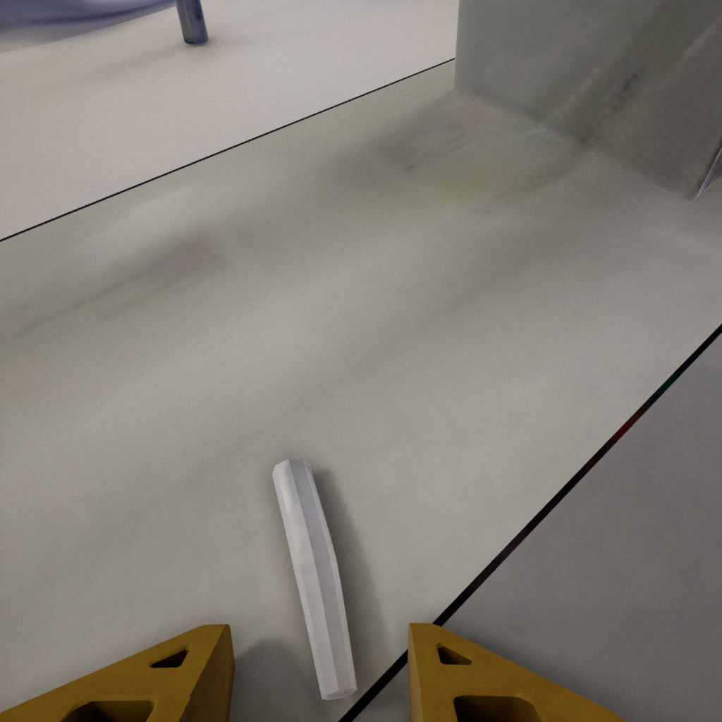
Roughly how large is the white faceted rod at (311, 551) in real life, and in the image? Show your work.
Physical size ≈ 4.5 cm
Endpoints: (291, 458), (344, 696)
Size in pixels = √((344 - 291)² + (696 - 458)²) = 244 px
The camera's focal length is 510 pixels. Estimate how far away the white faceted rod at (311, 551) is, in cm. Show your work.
Depth = focal length · physical size / size in pixels = 510 · 4.5 / 244 = 9.4 cm
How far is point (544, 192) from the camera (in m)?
0.19
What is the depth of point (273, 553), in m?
0.11
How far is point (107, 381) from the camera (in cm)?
13.4
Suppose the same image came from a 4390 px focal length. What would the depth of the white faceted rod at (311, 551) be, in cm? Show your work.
Depth = focal length · physical size / size in pixels = 4390 · 4.5 / 244 = 81.0 cm
